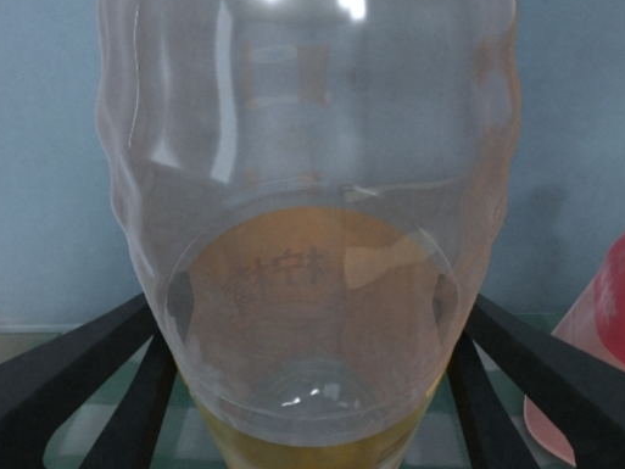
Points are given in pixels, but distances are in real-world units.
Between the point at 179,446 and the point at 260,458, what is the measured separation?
0.578 feet

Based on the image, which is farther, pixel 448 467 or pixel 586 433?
pixel 448 467

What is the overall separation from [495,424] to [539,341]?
34 mm

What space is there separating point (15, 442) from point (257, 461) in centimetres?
5.5

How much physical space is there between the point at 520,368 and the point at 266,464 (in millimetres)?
65

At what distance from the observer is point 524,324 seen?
0.255 feet

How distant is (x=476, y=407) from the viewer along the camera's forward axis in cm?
9.3

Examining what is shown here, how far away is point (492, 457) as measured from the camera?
0.087 meters

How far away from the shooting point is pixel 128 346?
0.081 meters

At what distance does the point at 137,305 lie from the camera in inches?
3.41

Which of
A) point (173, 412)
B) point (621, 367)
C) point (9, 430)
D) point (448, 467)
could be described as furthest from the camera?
point (173, 412)

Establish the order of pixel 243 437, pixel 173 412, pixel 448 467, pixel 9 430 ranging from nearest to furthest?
pixel 9 430 < pixel 243 437 < pixel 448 467 < pixel 173 412

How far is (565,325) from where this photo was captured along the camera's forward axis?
0.213 meters

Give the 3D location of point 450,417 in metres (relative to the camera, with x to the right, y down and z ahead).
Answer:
(0.095, 0.124, 0.242)

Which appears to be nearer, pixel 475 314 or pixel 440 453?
pixel 475 314

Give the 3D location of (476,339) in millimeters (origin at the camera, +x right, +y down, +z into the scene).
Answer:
(42, 26, 88)

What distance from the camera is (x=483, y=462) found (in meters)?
0.088

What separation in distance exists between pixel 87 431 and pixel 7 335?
0.407ft

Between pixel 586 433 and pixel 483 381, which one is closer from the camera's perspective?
pixel 586 433

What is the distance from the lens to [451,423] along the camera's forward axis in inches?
9.43

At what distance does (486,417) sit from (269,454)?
5.6cm

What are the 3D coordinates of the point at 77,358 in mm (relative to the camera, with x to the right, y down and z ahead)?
(-43, 22, 65)

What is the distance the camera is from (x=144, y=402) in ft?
0.309
